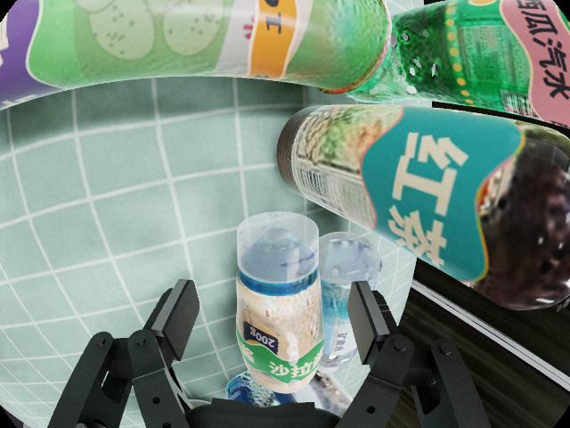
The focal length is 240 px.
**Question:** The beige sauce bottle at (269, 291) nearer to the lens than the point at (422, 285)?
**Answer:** yes

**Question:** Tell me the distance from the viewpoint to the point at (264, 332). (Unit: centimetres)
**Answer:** About 13.2 cm.

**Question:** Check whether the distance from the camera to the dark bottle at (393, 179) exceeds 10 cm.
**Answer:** no

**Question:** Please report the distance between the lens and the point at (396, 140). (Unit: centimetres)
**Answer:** I'd estimate 7.1 cm.

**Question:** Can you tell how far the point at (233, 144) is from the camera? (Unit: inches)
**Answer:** Roughly 5.2 in from the viewpoint.

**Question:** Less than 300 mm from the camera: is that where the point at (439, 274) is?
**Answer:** no

